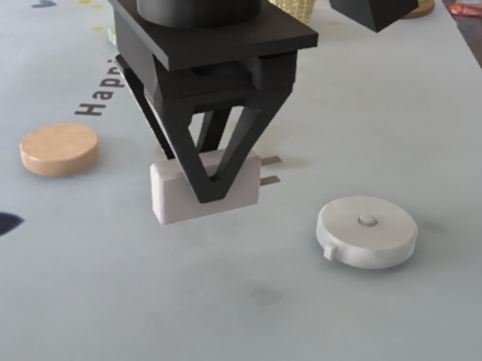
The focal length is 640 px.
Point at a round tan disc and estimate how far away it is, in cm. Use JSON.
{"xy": [56, 155], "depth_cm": 44.8}
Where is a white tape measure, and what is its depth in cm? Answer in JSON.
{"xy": [396, 248], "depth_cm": 35.5}
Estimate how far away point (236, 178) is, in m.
0.340
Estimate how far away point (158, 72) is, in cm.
27.3
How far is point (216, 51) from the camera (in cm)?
24.9
